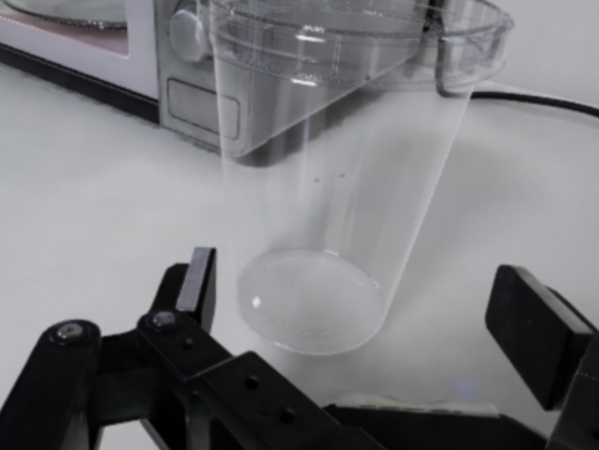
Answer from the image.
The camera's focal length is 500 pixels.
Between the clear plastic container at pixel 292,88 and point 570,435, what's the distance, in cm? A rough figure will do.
10
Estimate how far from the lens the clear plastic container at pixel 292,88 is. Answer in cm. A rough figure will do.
14
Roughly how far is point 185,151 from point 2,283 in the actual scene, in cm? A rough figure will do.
16
